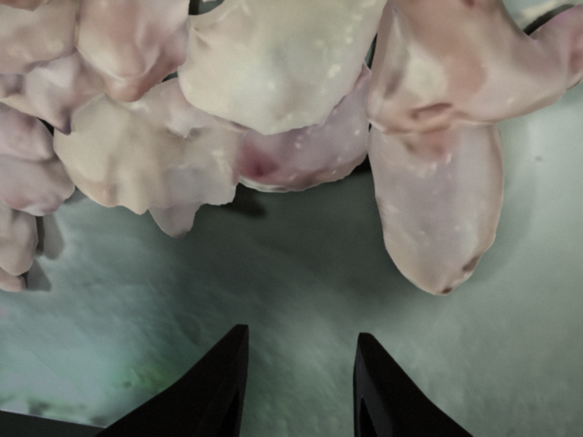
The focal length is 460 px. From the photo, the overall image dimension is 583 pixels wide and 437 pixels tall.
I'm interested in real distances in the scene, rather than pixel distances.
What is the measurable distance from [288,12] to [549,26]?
0.09 meters

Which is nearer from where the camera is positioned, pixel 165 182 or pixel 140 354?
pixel 165 182

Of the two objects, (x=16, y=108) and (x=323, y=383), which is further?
(x=323, y=383)

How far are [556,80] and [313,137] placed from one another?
0.09m

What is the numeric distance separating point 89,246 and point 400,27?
0.636 feet

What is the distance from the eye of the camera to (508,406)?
0.744 ft

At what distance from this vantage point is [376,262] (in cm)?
21.7

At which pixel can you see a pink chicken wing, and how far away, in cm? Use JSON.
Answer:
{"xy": [443, 178], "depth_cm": 17.4}

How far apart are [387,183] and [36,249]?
0.20m

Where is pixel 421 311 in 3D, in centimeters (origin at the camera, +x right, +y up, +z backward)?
(6.2, -4.4, -22.0)

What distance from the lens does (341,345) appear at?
0.24 m

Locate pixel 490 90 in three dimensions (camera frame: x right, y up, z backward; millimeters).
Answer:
(65, 42, -152)

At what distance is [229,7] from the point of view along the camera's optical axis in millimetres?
162

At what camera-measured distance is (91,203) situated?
24.3 cm

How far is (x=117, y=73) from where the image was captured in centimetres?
16.6

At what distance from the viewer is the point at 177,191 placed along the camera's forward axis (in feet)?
0.66

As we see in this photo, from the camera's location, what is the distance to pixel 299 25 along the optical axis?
155 millimetres
